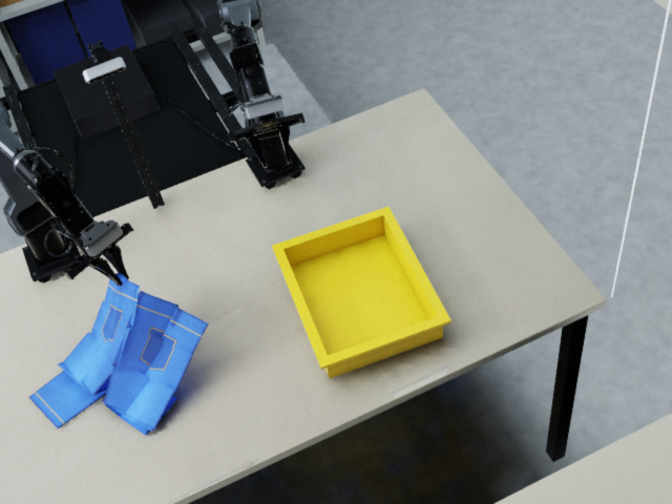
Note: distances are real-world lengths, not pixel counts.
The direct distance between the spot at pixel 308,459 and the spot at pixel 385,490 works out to 0.25 meters.
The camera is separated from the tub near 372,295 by 2.01 meters.
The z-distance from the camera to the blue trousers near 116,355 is 1.85 meters.
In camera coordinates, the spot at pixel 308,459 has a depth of 2.60 meters.
